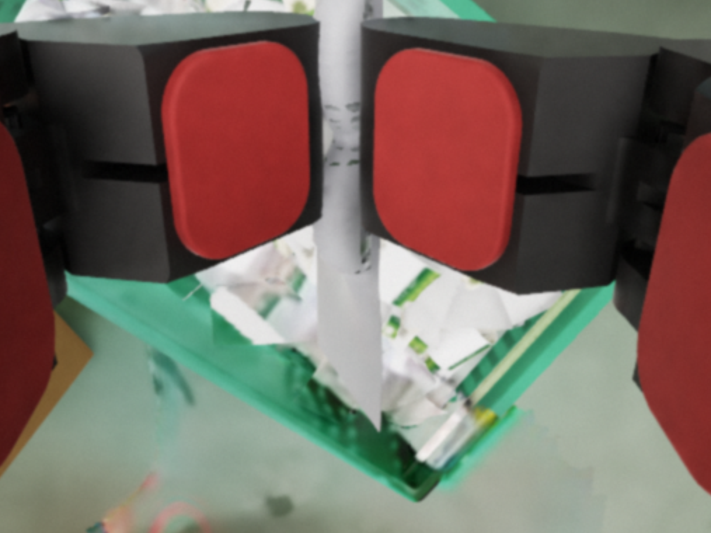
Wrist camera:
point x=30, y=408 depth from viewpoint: 8cm
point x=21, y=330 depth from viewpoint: 8cm
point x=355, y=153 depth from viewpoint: 14cm
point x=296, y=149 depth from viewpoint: 13cm
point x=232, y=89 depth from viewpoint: 11cm
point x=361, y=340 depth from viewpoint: 18cm
